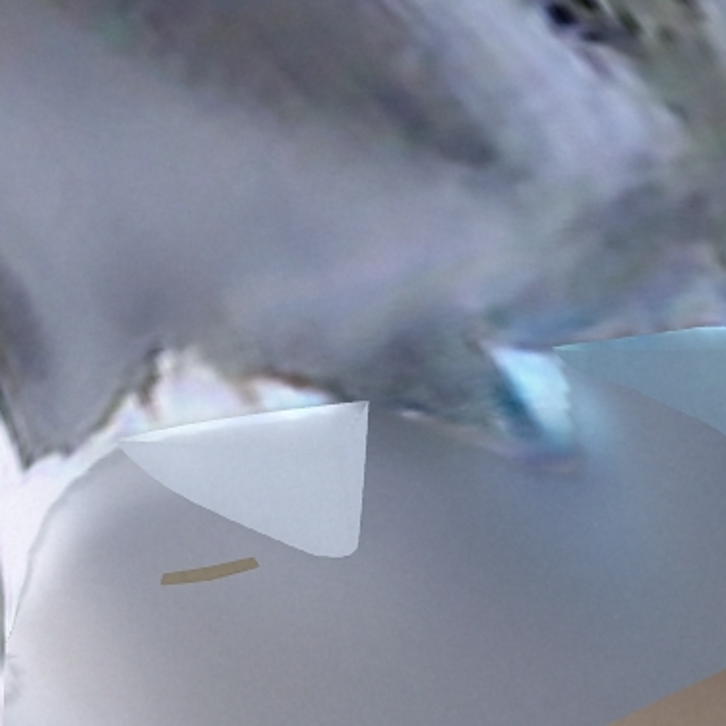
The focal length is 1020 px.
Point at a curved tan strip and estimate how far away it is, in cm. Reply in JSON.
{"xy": [181, 577], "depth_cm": 20.1}
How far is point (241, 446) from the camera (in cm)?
19.4
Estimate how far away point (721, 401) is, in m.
0.216
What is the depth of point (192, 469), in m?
0.199
